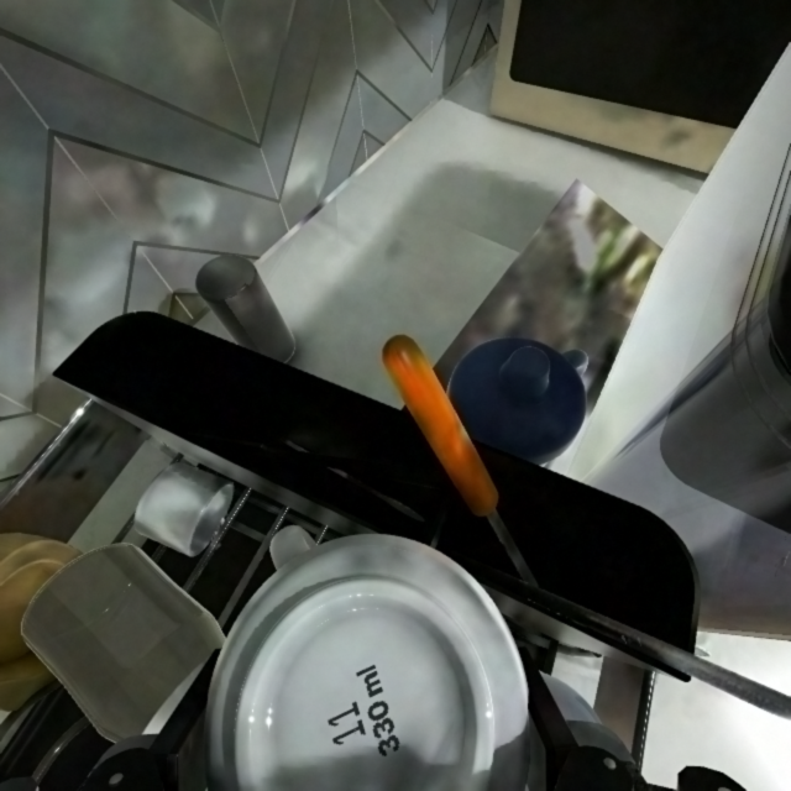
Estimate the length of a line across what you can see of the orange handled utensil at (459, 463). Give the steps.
Actual span ~ 1.6 cm
Endpoints: (446, 471), (478, 454)
Span in pixels = sqrt((478 - 446)**2 + (471 - 454)**2) = 36 px
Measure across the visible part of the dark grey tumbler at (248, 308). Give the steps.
Actual span ~ 11.1 cm
Endpoints: (211, 259), (287, 360)
Span in pixels = sqrt((287 - 211)**2 + (360 - 259)**2) = 126 px
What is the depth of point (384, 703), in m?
0.095
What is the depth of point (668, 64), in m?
0.436
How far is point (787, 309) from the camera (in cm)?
10.0
